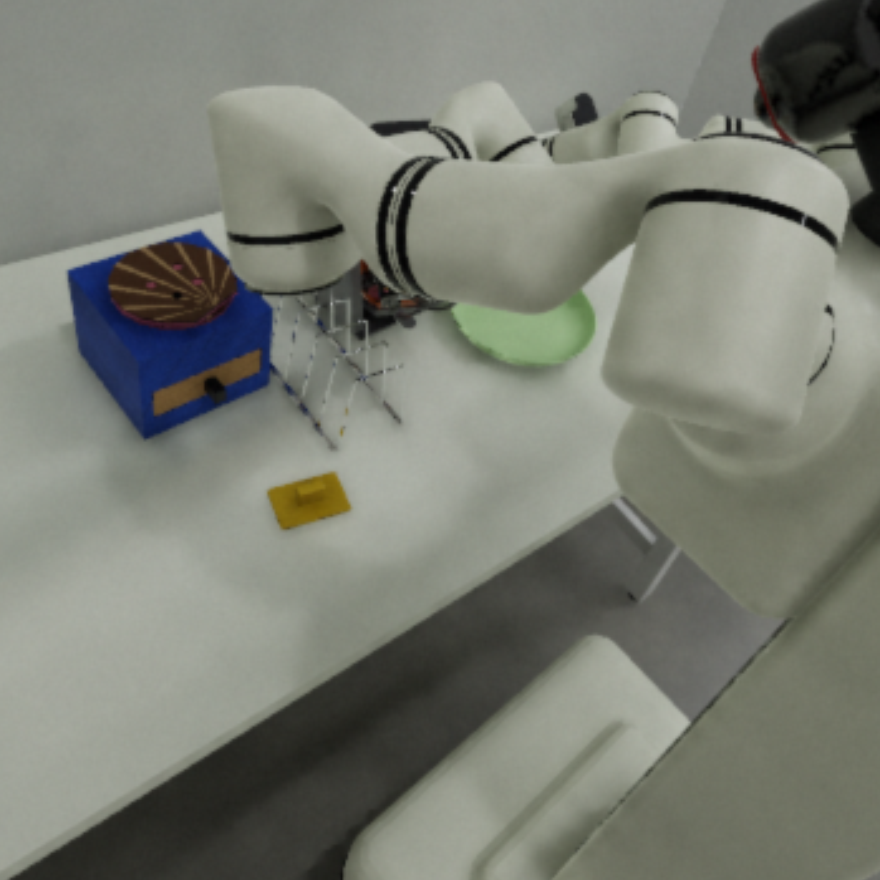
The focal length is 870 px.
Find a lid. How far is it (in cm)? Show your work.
Pixel: (329, 492)
Endpoints: (275, 510), (342, 490)
Size in pixels = √((342 − 275)² + (510 − 490)²) = 70 px
Actual size ≈ 6.7 cm
Distance from the camera = focal length × actual size ÷ size in pixels = 870 × 6.7 ÷ 70 = 83.3 cm
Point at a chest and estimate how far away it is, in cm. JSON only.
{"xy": [134, 361], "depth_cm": 79.0}
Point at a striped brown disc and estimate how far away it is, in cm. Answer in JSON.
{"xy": [147, 258], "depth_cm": 85.8}
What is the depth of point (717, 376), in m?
0.313
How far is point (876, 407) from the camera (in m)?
0.470
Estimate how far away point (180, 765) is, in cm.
67.7
